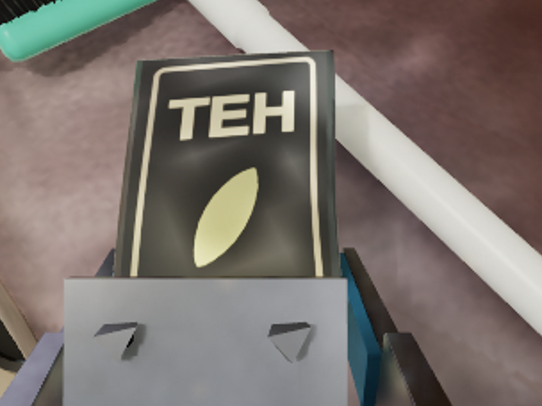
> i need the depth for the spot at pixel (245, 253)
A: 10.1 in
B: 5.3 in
B
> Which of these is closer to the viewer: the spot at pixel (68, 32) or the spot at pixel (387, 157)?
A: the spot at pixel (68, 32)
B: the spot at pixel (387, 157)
B
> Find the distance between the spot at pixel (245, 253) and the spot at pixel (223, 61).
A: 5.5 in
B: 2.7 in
B
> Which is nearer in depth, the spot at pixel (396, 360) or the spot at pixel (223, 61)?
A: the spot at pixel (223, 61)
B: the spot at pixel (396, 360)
B
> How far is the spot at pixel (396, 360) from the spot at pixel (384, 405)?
0.6 in
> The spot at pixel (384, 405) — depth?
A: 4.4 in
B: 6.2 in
A
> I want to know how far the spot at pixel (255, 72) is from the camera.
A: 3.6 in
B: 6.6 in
B
